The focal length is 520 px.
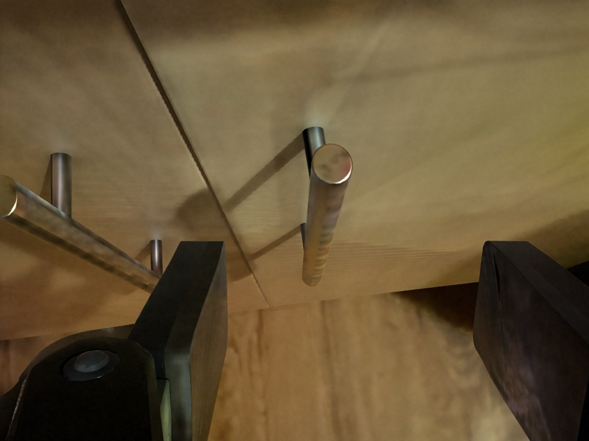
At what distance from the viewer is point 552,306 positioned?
67 millimetres

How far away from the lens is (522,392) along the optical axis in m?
0.074

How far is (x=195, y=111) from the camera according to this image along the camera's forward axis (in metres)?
0.162

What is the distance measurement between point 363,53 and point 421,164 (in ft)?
0.330

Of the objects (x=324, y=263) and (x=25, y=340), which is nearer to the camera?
(x=324, y=263)

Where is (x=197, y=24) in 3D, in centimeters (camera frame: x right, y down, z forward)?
(-2.3, -4.6, 12.2)

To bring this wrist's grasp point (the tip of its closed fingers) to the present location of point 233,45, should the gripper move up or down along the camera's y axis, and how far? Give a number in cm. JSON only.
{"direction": "up", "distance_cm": 5.7}

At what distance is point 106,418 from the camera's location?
4.2cm

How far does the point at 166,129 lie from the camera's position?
17.3cm

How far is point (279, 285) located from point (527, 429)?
461 millimetres

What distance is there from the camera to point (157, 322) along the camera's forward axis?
0.063 meters

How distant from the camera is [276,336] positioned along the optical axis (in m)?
0.807

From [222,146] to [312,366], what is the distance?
2.158 ft

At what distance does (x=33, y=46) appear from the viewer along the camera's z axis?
12.4 centimetres

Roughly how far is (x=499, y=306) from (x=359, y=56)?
0.278 ft

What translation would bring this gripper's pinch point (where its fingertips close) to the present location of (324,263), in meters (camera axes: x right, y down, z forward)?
(0.005, 0.010, 0.168)

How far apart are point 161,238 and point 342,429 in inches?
22.64

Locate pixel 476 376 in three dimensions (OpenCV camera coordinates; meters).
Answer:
(0.277, 0.238, 0.790)

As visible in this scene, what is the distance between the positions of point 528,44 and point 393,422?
0.722 m

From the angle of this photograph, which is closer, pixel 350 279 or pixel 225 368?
pixel 350 279

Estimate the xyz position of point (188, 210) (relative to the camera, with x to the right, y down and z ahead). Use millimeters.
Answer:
(-53, -5, 259)

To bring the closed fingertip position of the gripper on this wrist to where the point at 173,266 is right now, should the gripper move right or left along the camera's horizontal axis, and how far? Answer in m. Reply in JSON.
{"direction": "left", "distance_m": 0.029}

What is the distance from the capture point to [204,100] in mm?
156

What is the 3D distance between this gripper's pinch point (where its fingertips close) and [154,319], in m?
0.044

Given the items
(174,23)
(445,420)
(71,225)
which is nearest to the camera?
(174,23)

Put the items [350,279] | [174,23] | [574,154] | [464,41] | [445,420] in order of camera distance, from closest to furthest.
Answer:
1. [174,23]
2. [464,41]
3. [574,154]
4. [350,279]
5. [445,420]

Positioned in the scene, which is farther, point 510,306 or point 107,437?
point 510,306
